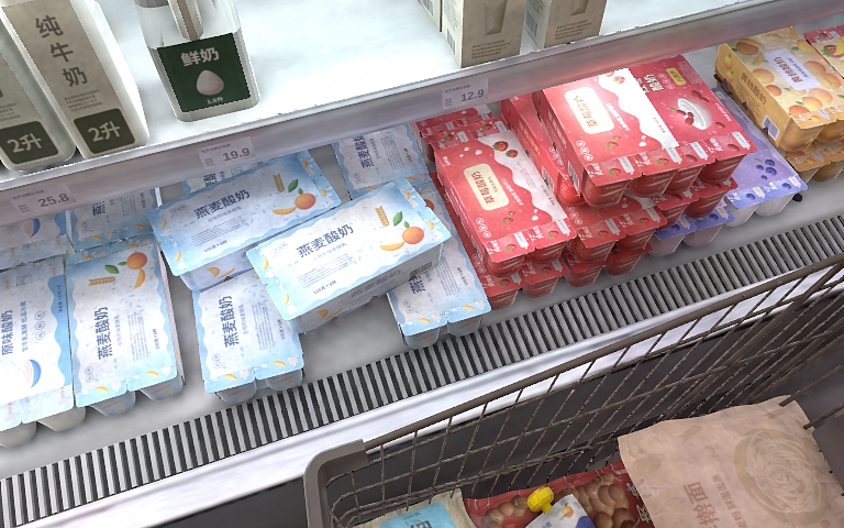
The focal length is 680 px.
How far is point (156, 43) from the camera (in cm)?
65.8
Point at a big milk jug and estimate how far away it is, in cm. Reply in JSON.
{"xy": [98, 97], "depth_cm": 64.5}
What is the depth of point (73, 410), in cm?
87.3
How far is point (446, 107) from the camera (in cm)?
78.7
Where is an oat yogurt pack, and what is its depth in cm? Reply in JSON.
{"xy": [190, 248], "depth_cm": 90.9}
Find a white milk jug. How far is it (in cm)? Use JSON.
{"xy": [211, 55], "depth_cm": 68.0}
